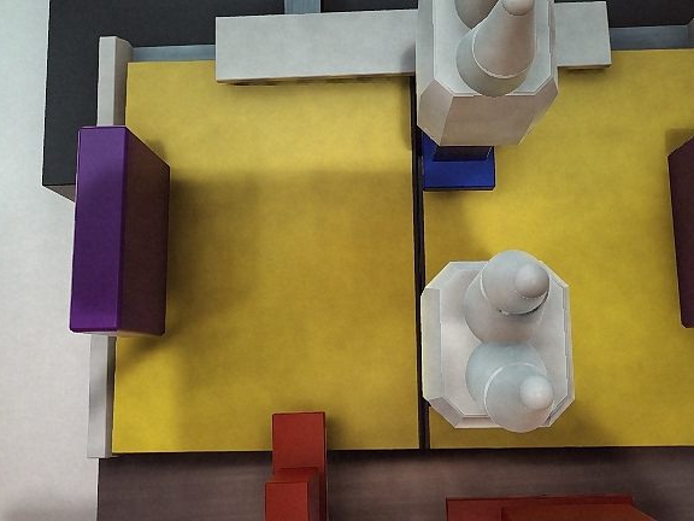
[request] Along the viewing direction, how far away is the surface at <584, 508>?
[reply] The surface at <584, 508> sits about 5.2 inches away.
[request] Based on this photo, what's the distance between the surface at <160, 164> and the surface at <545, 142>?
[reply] I'd say 3.4 inches.
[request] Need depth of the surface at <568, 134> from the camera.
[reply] 6.1 inches from the camera.
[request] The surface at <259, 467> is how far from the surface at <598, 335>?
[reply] My estimate is 3.2 inches.
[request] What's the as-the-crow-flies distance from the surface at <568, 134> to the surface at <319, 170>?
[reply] They're about 2.3 inches apart.
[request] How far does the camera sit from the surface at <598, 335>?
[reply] The camera is 5.8 inches from the surface at <598, 335>.
